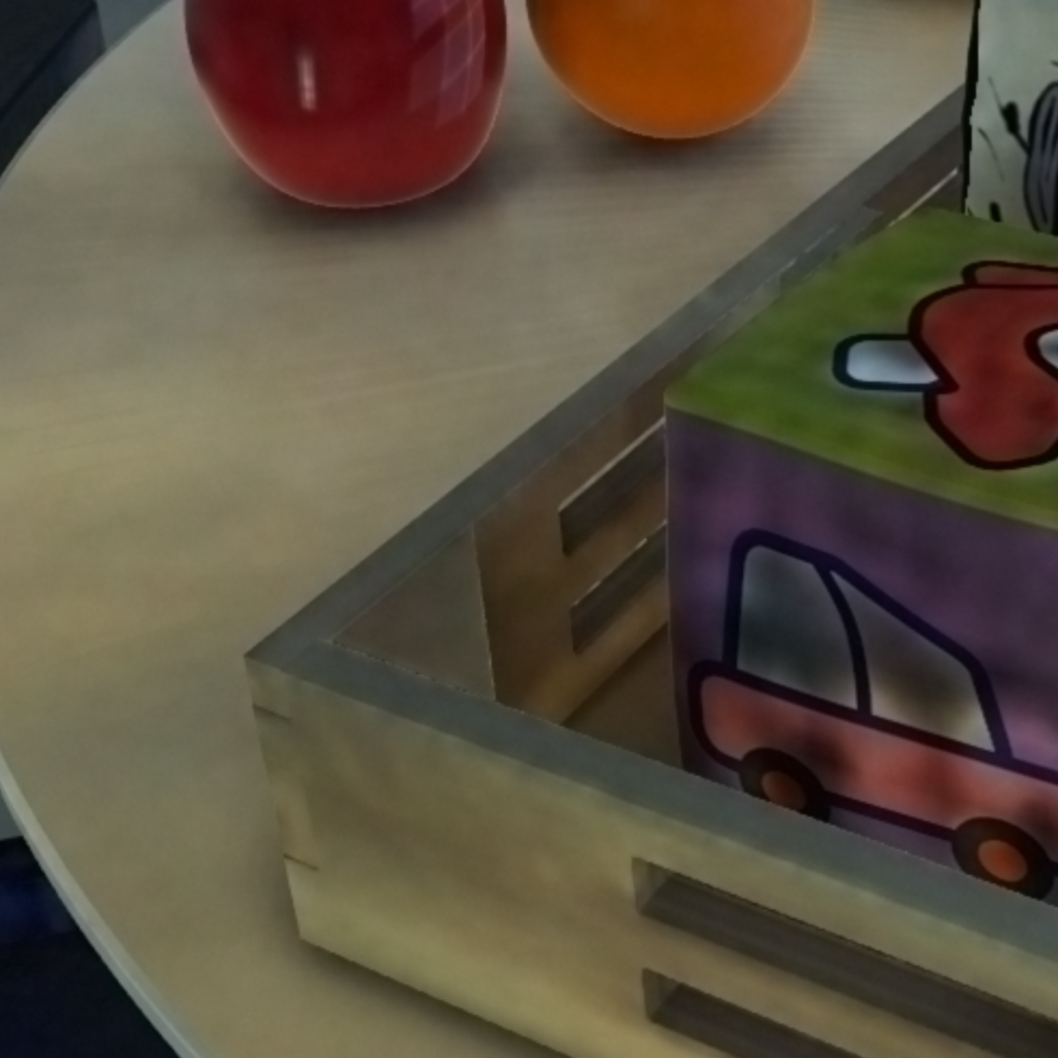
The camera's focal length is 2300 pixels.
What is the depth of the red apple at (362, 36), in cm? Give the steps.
True span ~ 7.3 cm
Edge pixels: (187, 36), (505, 36)
Apparent span = 505 - 187 = 318 px
Distance from the camera = focal length * true span / apparent span = 2300 * 7.3 / 318 = 52.8 cm
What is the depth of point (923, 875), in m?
0.281
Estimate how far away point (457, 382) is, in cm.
49.2
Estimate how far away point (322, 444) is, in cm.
47.3
